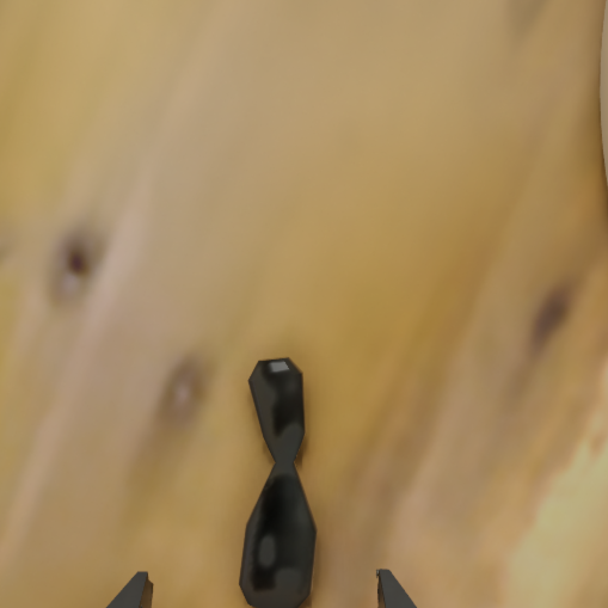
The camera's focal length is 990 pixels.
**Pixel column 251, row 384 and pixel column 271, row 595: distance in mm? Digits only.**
35

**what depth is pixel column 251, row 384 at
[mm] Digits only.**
159

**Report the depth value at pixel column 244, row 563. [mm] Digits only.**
160

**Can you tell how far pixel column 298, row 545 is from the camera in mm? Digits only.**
159

